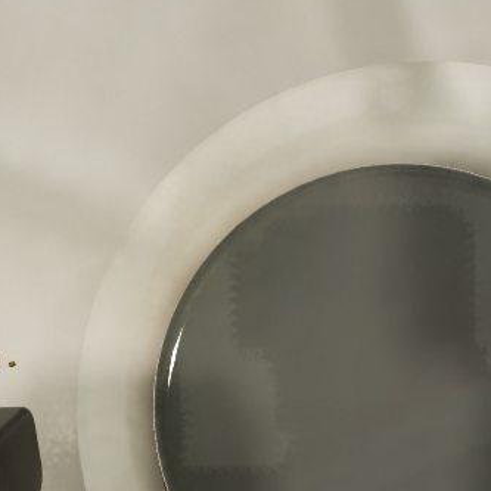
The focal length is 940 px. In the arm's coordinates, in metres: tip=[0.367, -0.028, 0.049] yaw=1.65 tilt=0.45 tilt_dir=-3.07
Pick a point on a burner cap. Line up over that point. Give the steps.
Burner cap: pixel (322, 416)
Spot straight below the gripper: (393, 431)
Error right in the picture: about -0.010 m
Error up in the picture: about 0.002 m
Picture right, in the arm's axes = (cos(yaw), sin(yaw)) = (cos(1.65), sin(1.65)) = (-0.079, 0.997)
Picture up, in the arm's axes = (-sin(yaw), cos(yaw)) = (-0.997, -0.079)
Move = error right * picture right + error up * picture up = -0.010 * (-0.079, 0.997) + 0.002 * (-0.997, -0.079) = (-0.001, -0.010) m
Goal = tip + move = (0.367, -0.028) + (-0.001, -0.010) = (0.366, -0.038) m
Distance to move = sqrt((-0.001)^2 + (-0.010)^2) = 0.010 m
Lined up to begin with (within 0.02 m)? 0.010 < 0.02, so yes
